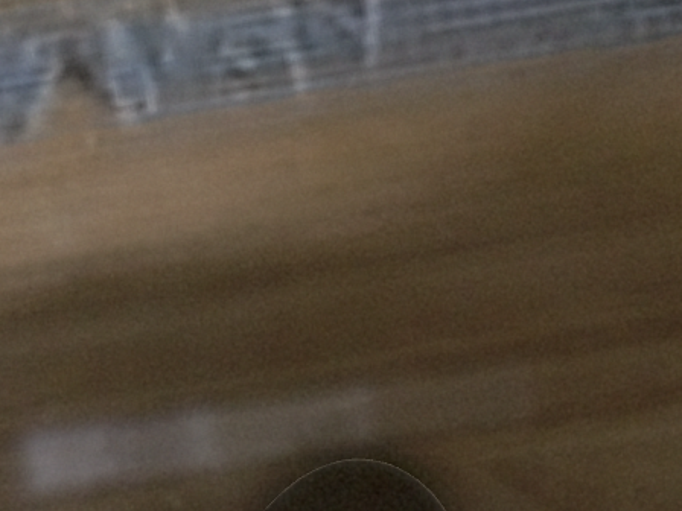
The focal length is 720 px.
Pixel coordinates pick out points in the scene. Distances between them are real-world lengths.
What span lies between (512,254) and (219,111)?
56 millimetres

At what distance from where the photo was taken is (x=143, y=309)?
0.421 ft

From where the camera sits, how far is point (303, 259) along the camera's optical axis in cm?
12.7

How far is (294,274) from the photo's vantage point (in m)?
0.13

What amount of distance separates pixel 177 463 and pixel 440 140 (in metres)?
0.07

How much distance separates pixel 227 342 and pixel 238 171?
3.0 centimetres

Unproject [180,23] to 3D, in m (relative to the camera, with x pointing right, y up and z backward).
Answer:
(-0.026, 0.038, -0.125)

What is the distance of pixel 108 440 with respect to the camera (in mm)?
130

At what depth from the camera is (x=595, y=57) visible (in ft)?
0.40

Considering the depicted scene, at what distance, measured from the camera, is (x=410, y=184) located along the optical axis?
0.411ft

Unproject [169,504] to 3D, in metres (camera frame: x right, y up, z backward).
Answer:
(-0.032, -0.046, -0.131)

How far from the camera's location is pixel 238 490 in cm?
13.0

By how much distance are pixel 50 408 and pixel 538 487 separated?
9.0 cm

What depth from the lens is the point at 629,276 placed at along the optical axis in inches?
4.93

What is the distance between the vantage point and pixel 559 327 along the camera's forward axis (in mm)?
126

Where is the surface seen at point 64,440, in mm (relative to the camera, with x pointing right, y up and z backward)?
(-50, -34, -130)
